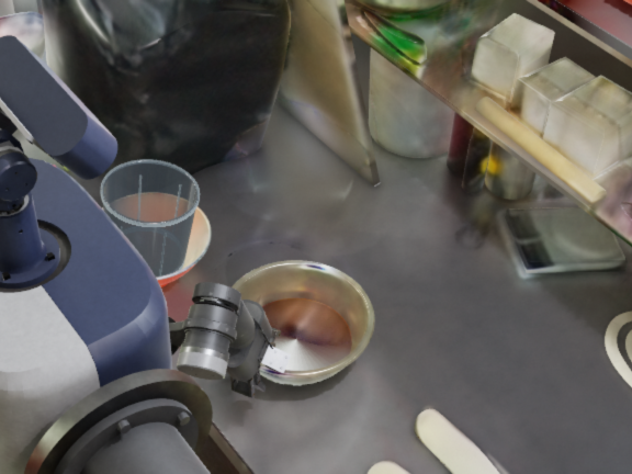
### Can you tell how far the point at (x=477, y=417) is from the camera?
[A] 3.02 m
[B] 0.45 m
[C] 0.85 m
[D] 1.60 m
[D]

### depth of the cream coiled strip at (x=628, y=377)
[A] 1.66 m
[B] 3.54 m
[A]

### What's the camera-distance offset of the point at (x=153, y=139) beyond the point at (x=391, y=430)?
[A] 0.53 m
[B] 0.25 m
[B]

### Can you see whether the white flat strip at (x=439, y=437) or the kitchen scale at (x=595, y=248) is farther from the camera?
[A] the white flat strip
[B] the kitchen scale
[B]

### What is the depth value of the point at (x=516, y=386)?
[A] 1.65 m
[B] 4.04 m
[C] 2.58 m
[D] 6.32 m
[A]

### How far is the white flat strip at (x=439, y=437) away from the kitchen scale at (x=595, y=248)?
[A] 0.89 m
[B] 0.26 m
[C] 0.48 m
[C]

